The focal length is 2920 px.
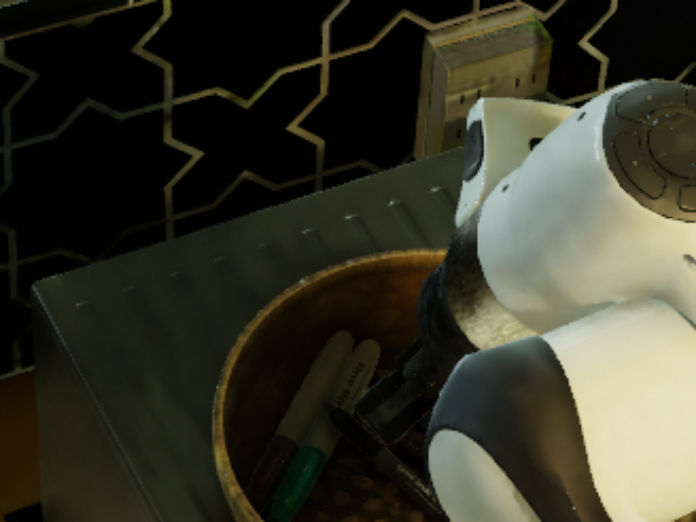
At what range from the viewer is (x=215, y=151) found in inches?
74.59

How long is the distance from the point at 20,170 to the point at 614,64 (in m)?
0.43

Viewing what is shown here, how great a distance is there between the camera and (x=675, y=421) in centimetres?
120.5

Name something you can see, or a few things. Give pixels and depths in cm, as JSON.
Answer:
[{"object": "marker", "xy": [312, 387], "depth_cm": 161.3}]

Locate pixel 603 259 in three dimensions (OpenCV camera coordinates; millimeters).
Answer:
(108, -1, 1233)

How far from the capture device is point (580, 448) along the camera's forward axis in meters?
1.18

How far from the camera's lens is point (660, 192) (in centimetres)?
120.1

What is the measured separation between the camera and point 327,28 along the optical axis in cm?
185.6

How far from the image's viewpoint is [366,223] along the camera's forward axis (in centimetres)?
173.3

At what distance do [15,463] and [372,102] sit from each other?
33.3 centimetres

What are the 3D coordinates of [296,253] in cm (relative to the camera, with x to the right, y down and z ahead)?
(-3.0, -0.4, 171.5)

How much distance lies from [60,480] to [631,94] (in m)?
0.65

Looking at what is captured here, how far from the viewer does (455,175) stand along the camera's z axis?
1762 mm

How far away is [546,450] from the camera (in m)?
1.18

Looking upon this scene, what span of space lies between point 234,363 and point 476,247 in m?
0.30
